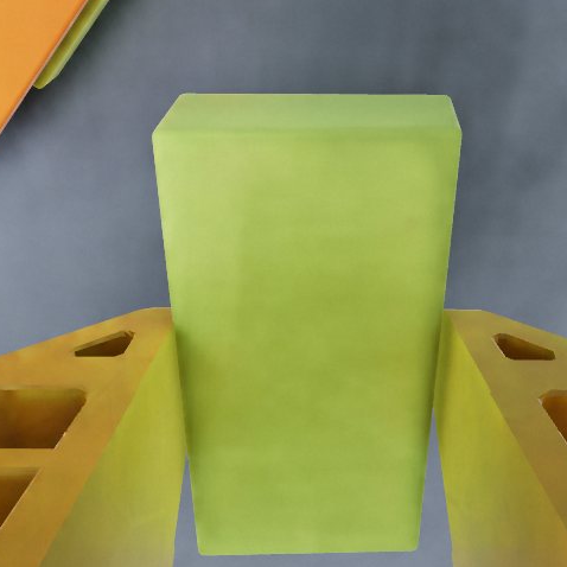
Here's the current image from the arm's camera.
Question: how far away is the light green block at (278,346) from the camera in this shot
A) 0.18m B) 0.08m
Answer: B)

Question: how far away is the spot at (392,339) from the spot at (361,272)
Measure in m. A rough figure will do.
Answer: 0.01m

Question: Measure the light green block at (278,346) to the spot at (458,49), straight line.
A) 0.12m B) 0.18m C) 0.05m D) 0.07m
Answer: D)

